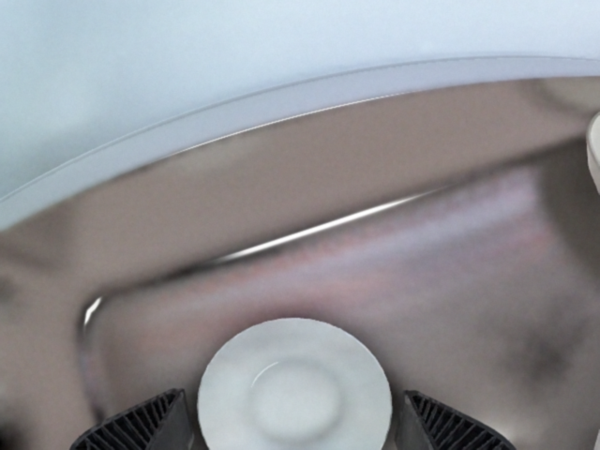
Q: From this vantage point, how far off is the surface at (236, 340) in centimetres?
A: 10.5
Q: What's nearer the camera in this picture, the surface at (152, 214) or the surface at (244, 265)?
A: surface at (152, 214)
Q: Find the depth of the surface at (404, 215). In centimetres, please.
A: 14.4
